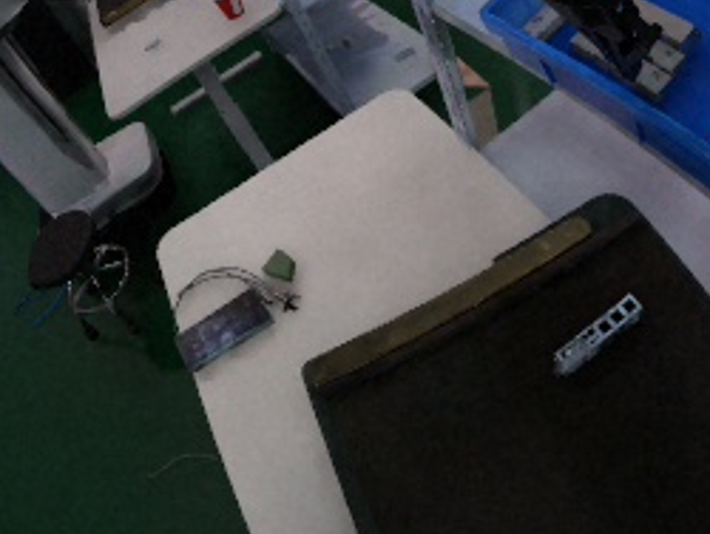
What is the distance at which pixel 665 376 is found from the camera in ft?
1.93

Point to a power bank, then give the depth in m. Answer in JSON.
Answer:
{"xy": [194, 345], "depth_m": 0.866}

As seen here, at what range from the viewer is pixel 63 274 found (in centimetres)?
160.4

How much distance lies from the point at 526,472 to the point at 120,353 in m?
1.67

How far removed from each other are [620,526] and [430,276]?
45.0 cm

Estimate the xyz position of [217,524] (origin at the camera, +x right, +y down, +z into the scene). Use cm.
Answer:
(-37.1, 76.9, 144.8)

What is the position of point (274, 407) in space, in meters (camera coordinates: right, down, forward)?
(-0.114, 0.211, 0.785)

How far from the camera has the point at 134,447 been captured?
5.437ft

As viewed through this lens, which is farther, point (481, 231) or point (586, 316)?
point (481, 231)

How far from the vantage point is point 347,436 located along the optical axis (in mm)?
674

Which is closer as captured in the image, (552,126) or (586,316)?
(586,316)

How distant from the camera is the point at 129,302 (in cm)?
200.2

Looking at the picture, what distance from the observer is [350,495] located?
633mm

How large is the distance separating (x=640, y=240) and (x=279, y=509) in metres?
0.61

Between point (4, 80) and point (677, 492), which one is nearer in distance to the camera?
point (677, 492)

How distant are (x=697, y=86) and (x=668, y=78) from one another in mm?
34

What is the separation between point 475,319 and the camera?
0.69m

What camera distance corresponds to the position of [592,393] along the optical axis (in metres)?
0.61
